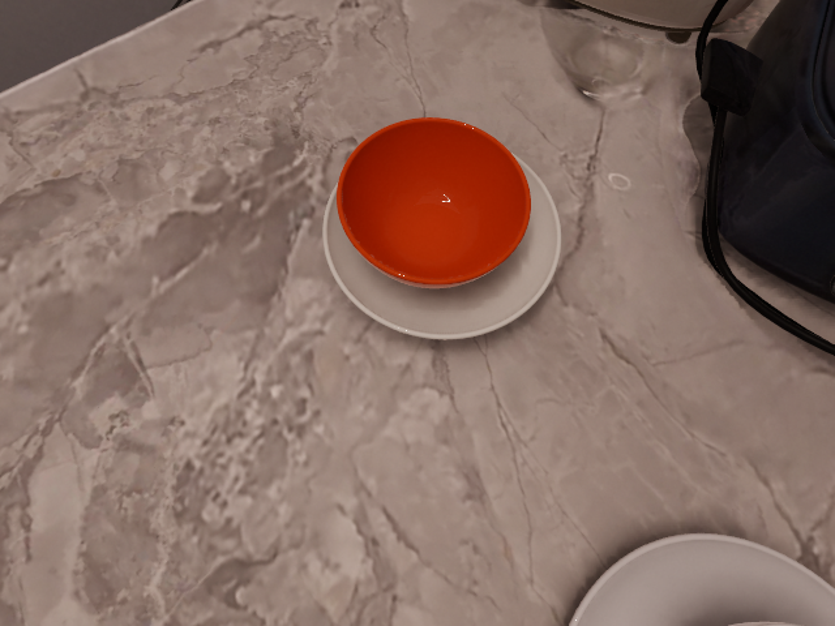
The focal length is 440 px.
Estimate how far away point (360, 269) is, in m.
0.292
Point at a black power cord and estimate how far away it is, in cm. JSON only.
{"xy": [711, 16], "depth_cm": 30.4}
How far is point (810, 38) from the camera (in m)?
0.257
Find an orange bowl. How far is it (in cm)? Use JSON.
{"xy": [427, 200], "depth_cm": 31.3}
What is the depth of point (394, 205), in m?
0.308
